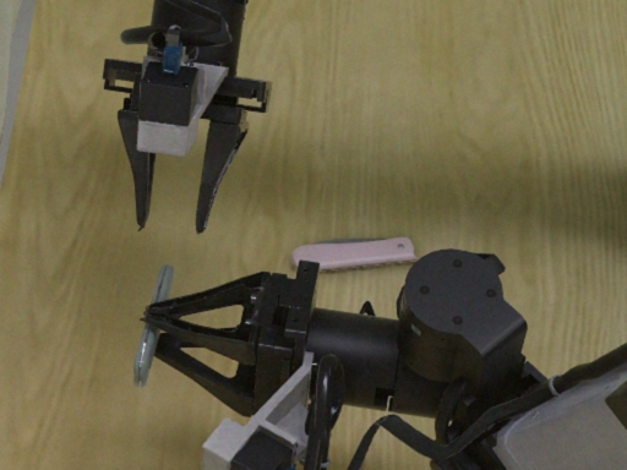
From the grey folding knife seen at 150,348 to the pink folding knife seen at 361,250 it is 0.3 meters.
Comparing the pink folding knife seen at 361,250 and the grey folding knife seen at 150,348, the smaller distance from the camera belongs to the grey folding knife.
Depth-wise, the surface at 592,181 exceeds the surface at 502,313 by 0.4 meters.
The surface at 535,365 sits 1.3 meters from the camera.
